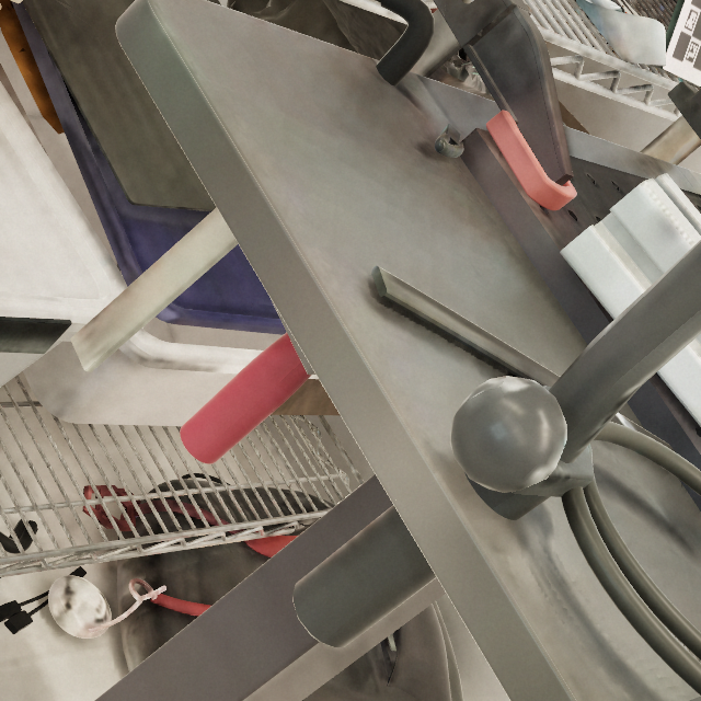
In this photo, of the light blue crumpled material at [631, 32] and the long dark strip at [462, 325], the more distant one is the light blue crumpled material.
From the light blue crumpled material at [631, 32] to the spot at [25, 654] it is 73 cm.
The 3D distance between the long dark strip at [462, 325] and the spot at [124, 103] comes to 93 cm.
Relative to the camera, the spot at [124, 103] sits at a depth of 137 cm.
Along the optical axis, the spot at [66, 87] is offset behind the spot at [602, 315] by 76 cm.
